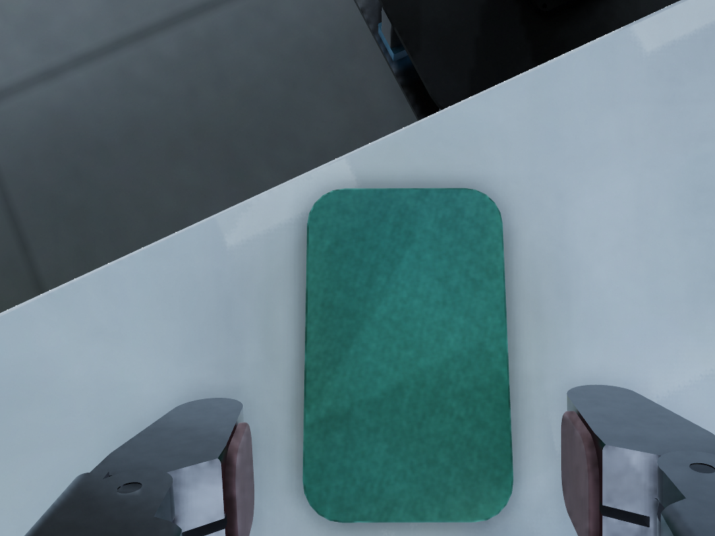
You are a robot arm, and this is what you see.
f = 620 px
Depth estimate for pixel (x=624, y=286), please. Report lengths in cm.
23.7 cm

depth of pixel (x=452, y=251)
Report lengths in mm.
211 mm

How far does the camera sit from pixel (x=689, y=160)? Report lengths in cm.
24.4 cm

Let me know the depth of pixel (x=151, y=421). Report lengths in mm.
235 mm

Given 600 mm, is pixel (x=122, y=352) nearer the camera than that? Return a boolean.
true

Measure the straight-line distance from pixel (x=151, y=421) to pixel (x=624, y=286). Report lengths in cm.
18.6 cm

